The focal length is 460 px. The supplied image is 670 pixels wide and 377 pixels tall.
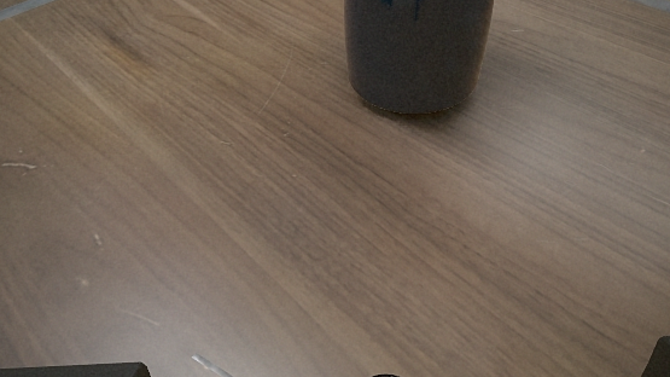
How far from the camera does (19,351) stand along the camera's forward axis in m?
0.198

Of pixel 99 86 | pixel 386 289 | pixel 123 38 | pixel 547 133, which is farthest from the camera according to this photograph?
pixel 123 38

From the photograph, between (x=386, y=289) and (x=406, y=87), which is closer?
(x=386, y=289)

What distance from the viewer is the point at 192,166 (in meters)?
0.262

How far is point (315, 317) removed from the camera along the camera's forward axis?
7.84 inches

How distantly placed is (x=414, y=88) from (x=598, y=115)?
11.5 centimetres

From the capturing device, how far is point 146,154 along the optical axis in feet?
0.887

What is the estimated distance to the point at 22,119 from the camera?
11.70 inches

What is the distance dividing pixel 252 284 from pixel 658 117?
25.1 centimetres

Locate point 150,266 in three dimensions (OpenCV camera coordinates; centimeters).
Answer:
(-8.8, 3.7, 22.1)

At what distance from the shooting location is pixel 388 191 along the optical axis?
0.241 meters

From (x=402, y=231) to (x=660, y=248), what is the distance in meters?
0.121

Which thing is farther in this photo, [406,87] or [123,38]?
[123,38]

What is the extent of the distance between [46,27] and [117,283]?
0.862ft

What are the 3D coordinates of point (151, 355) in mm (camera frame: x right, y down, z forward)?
(-76, 69, 193)

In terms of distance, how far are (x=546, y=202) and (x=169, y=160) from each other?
0.207 metres

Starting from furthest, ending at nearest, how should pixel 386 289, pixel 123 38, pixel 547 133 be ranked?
1. pixel 123 38
2. pixel 547 133
3. pixel 386 289

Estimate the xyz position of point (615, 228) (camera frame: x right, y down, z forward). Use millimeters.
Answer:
(136, 20, 218)

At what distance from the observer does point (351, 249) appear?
0.220m

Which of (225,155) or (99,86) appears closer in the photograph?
(225,155)

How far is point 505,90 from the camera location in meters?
0.289

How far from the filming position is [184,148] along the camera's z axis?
0.891 feet

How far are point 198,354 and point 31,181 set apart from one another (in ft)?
0.495
